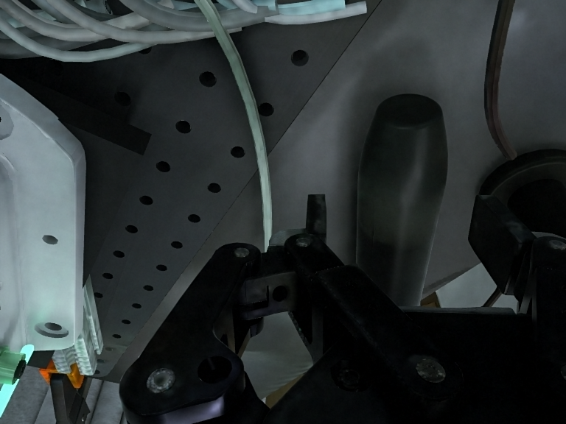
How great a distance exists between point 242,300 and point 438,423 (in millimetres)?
63

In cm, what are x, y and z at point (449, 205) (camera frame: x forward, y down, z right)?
(22.7, -0.4, 9.3)

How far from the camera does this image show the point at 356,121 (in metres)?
0.187

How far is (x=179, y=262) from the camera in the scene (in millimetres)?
239

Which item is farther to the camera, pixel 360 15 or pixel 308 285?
pixel 360 15

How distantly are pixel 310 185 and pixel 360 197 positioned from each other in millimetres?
36

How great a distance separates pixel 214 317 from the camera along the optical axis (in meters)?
0.093

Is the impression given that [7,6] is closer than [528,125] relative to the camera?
Yes

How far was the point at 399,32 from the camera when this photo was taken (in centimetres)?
15.8

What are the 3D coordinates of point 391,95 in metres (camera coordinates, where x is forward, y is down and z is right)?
(0.178, -0.051, 0.048)

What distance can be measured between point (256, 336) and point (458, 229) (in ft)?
0.607

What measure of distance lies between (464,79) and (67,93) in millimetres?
162

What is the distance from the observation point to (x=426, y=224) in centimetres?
18.3

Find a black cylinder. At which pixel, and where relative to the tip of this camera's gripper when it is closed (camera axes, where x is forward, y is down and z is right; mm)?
(407, 217), offset (7, 2, 8)

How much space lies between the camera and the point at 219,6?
13.5 cm

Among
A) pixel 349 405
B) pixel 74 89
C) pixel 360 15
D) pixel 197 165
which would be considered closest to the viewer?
pixel 349 405

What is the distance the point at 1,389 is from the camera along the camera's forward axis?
203mm

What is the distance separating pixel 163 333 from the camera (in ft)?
0.290
